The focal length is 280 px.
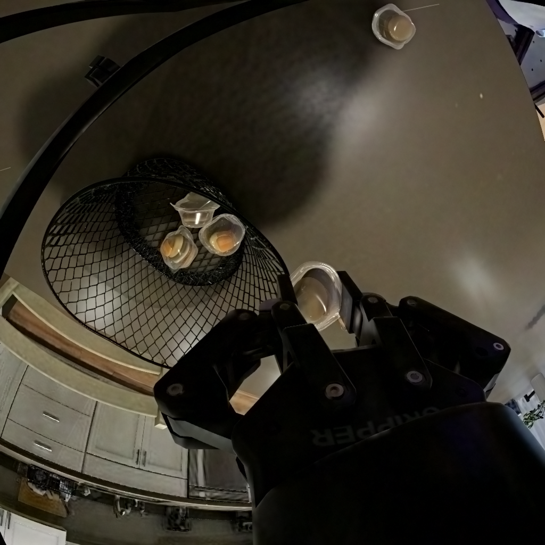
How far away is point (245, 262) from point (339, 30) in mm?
254

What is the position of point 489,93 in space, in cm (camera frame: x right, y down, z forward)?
(24.0, -19.7, 19.9)

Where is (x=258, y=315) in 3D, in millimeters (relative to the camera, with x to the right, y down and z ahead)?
(-6, 20, 129)

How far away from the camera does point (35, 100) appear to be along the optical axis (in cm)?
16.5

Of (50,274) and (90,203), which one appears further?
(50,274)

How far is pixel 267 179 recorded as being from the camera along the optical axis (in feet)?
0.833

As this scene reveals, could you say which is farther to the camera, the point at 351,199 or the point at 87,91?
the point at 351,199

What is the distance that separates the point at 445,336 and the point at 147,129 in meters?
0.263

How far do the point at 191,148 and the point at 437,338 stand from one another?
234 mm

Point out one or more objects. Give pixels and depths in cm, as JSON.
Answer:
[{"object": "cream wooden chair", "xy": [57, 372], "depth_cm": 41.2}, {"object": "translucent plastic food package", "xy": [387, 20], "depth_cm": 14.1}, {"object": "black wire mesh basket", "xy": [186, 185], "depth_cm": 14.3}]

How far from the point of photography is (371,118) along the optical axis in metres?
0.223

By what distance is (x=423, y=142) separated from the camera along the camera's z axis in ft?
0.782

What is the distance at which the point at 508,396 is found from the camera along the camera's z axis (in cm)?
94.0

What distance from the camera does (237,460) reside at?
2.85 inches

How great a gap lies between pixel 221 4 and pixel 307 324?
24.5 cm

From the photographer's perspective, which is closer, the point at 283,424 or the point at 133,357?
the point at 283,424

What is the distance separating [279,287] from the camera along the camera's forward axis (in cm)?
14.9

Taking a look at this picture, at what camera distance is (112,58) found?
0.163 meters
